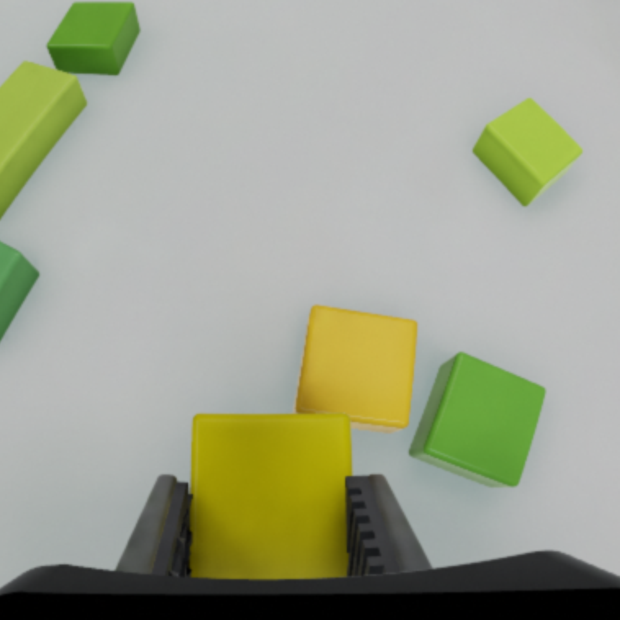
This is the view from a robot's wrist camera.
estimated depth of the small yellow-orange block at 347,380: 12.6 centimeters
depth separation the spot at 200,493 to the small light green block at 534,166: 7.0 centimeters
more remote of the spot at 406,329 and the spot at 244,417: The spot at 406,329
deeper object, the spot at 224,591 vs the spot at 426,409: The spot at 426,409
